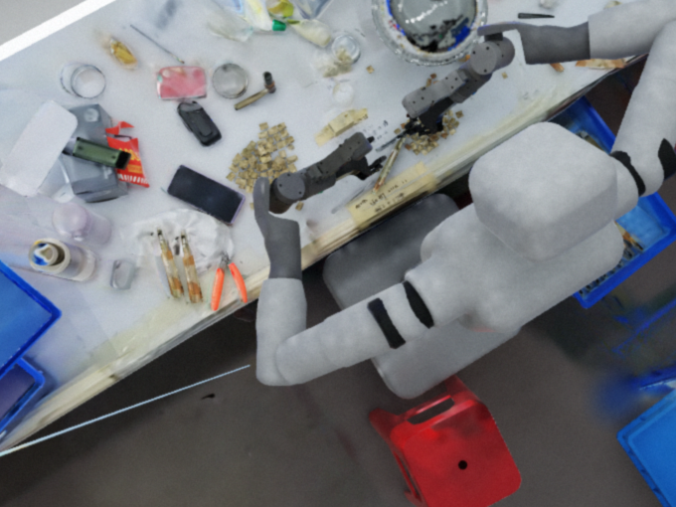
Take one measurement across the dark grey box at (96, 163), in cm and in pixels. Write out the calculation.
Actual span: about 20.6 cm
Edge pixels: (91, 103), (100, 199)
Span in the image = sqrt((100 - 91)^2 + (199 - 103)^2) = 96 px
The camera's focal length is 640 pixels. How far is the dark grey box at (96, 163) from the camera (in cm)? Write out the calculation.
Distance from the camera = focal length * actual span / span in the image = 640 * 20.6 / 96 = 137.3 cm
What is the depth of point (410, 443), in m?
1.766
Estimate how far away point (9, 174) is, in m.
1.350
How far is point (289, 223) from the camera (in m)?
1.201
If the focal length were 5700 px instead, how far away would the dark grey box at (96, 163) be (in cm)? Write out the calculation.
Distance from the camera = focal length * actual span / span in the image = 5700 * 20.6 / 96 = 1223.1 cm
